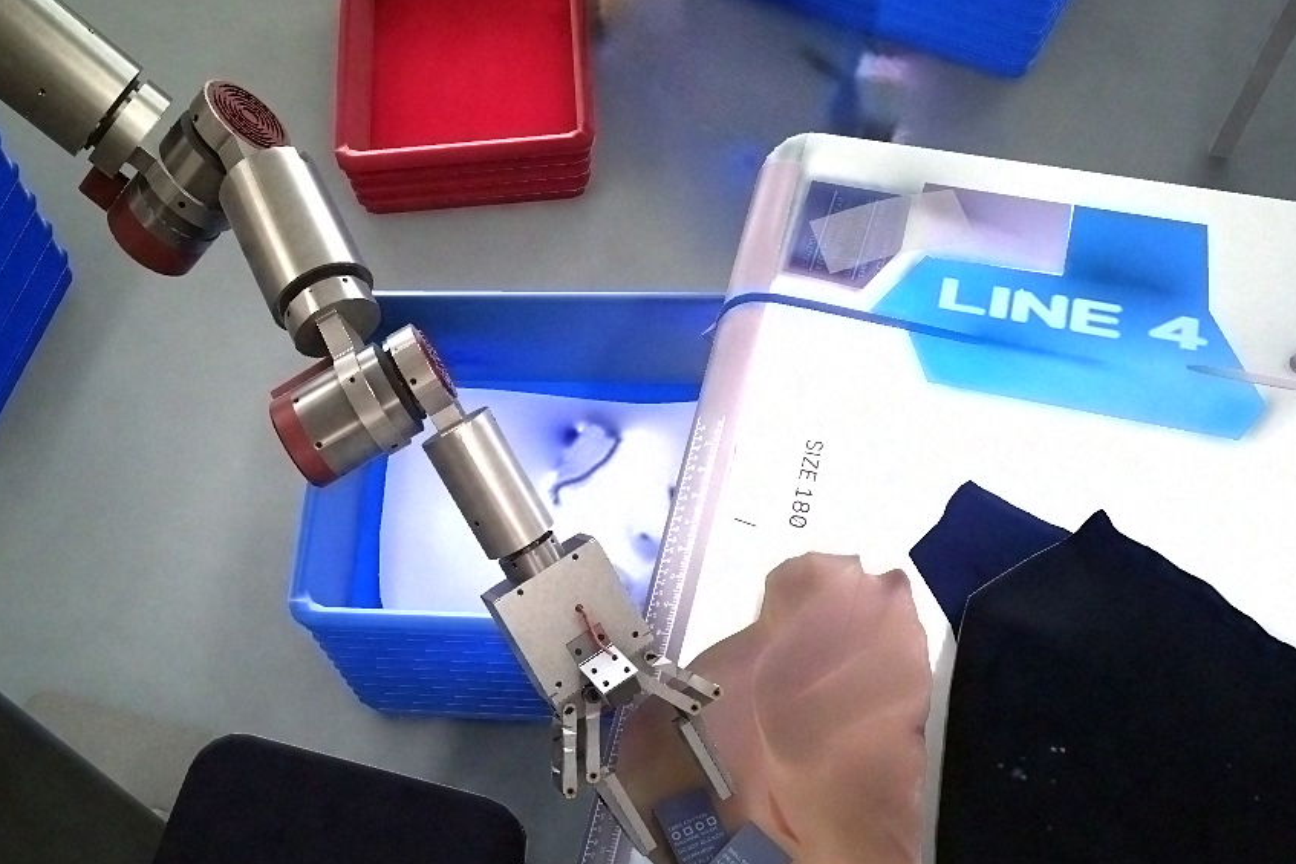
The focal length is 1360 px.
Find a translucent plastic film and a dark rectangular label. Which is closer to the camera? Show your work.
Translucent plastic film: pixel (938, 220), depth ~ 119.5 cm
Dark rectangular label: pixel (687, 823), depth ~ 96.1 cm
Comparison: 96.1 < 119.5
Closer to the camera: dark rectangular label
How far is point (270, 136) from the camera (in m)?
0.969
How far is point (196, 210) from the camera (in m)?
0.974
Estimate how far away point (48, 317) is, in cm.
218.8
